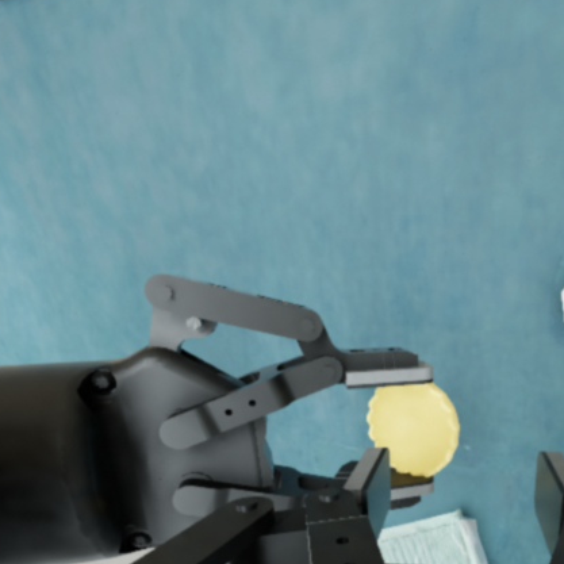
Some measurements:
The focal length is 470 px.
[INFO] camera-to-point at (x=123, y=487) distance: 0.186 meters
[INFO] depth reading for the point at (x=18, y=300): 0.675 meters
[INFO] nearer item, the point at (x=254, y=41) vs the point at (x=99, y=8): the point at (x=254, y=41)
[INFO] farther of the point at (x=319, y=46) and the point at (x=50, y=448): the point at (x=319, y=46)
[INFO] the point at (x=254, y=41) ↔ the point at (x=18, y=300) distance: 0.424 meters
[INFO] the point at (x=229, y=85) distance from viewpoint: 0.438 meters
